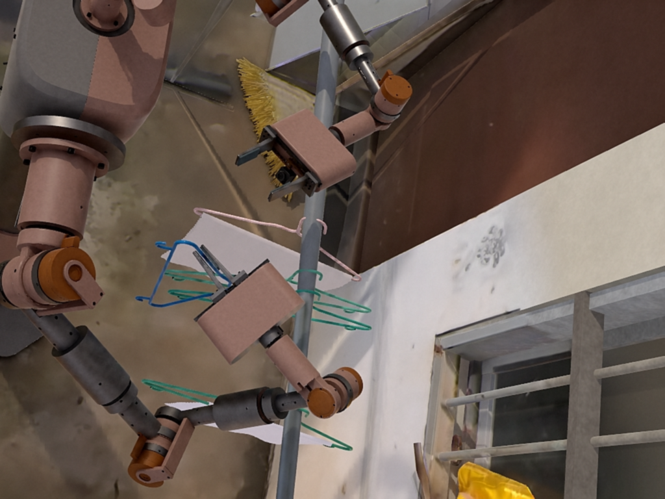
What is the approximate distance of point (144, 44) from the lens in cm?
133.6

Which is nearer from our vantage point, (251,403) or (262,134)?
(251,403)

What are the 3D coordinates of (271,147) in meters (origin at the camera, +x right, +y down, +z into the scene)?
(-0.103, -0.174, 1.524)

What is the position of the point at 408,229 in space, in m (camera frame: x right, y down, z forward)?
(0.255, -0.068, 2.995)

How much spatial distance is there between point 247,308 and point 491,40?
5.812 feet

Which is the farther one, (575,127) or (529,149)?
(529,149)

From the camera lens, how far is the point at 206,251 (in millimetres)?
1379

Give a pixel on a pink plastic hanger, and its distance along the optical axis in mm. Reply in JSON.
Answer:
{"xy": [215, 212], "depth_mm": 1805}

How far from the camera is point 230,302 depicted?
4.433ft

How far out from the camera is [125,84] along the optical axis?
4.282ft

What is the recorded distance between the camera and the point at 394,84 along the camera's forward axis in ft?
5.13

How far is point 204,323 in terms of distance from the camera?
134.9 cm

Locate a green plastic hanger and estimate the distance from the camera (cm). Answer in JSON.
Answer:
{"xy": [143, 381], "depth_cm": 168.0}

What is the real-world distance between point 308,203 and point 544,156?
2.955ft

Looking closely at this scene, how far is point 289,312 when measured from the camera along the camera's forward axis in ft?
4.42

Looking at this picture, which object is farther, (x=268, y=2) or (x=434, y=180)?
(x=434, y=180)

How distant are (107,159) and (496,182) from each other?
1441 mm

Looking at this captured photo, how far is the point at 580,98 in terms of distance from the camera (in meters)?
2.29

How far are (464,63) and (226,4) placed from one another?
79.9cm
